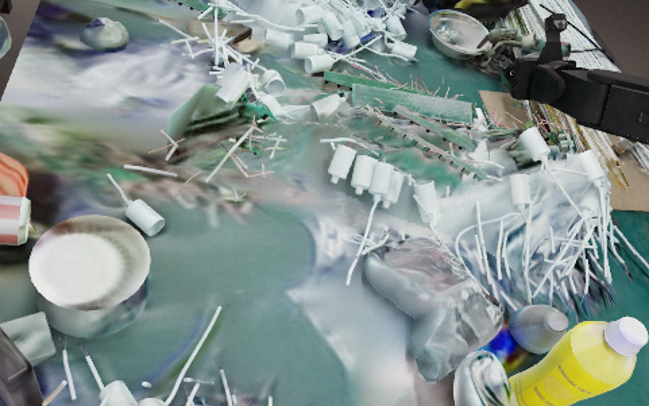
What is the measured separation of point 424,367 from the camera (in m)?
0.655

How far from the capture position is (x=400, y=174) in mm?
783

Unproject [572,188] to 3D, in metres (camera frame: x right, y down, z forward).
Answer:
(0.347, -0.021, 0.815)

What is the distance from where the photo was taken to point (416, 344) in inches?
26.39

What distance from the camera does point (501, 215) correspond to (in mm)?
816

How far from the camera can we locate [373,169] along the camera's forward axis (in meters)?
0.780

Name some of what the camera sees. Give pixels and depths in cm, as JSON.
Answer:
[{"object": "dark box", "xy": [3, 368], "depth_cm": 46.2}]

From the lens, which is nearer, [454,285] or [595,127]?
[454,285]

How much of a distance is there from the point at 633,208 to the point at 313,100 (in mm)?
565

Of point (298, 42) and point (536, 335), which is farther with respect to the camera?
point (298, 42)

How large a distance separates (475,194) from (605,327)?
29.3 cm

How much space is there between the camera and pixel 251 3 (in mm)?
1032

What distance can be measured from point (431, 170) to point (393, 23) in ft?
1.288

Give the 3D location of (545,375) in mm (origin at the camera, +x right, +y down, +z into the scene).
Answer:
(235, 184, 614)

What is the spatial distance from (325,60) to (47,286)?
582 millimetres

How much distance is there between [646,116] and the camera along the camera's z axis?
771 mm

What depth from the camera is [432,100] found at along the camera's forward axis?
88.5 centimetres

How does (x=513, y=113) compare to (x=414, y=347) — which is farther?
(x=513, y=113)
